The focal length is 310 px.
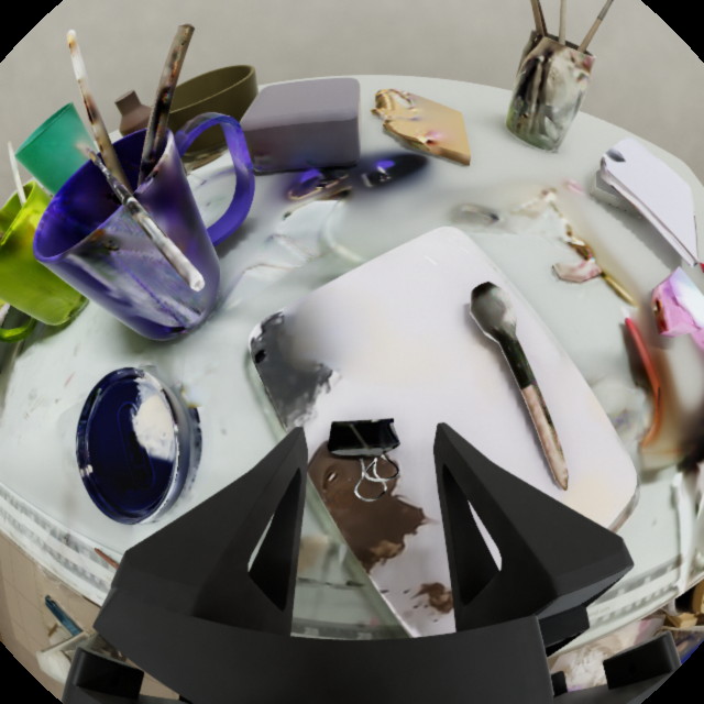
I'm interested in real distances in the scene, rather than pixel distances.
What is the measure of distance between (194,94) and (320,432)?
0.38m

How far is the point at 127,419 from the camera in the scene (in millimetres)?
145

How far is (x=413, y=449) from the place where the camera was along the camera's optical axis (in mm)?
132

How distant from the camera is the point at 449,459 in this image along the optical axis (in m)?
0.09

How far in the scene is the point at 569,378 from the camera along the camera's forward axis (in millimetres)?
137

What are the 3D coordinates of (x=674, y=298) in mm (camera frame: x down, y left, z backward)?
(-35, -210, -124)

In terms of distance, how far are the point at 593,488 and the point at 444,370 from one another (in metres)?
0.10

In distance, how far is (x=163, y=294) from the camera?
12.8 centimetres

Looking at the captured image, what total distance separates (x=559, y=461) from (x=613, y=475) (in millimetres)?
46

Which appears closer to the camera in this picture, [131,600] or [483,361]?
[131,600]

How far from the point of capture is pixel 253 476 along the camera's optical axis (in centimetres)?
7.1

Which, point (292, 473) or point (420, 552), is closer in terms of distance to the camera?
point (292, 473)

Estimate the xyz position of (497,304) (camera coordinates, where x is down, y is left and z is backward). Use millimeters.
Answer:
(-22, -66, -131)

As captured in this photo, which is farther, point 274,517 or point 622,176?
point 622,176

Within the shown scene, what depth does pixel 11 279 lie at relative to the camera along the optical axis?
114 millimetres

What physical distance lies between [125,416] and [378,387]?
0.14 m

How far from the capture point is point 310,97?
17.9 centimetres
